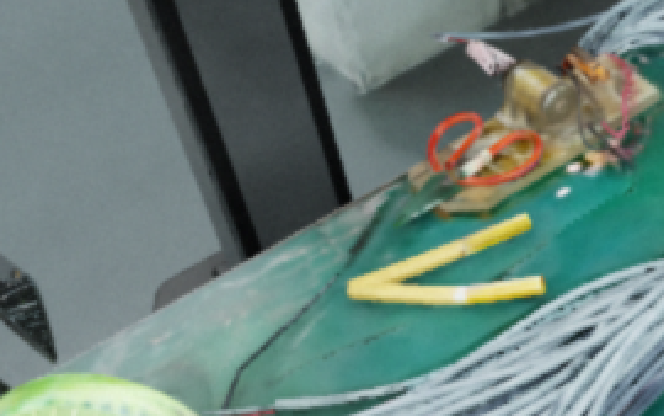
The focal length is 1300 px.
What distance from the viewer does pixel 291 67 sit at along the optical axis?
4.572 ft

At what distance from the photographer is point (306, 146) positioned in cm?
145.4

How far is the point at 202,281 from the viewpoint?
1788mm

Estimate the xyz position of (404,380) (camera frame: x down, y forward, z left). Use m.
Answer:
(0.119, 0.899, -0.050)

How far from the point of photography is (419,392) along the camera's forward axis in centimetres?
85.1

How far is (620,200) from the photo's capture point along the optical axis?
98.7 cm

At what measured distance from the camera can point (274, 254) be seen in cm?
103.2

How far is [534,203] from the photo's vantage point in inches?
39.67

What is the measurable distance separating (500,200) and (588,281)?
120mm

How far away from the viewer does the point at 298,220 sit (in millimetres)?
1501

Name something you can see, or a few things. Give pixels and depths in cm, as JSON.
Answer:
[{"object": "red handled pliers", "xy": [441, 193], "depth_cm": 102.1}, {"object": "single grey cable", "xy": [286, 407], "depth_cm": 89.1}, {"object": "yellow v-shaped bar", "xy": [382, 279], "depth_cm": 96.4}, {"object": "base board", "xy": [537, 87], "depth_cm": 104.9}]

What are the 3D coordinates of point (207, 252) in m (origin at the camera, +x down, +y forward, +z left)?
(0.077, 2.300, 0.213)

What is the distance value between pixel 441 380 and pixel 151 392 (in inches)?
9.04
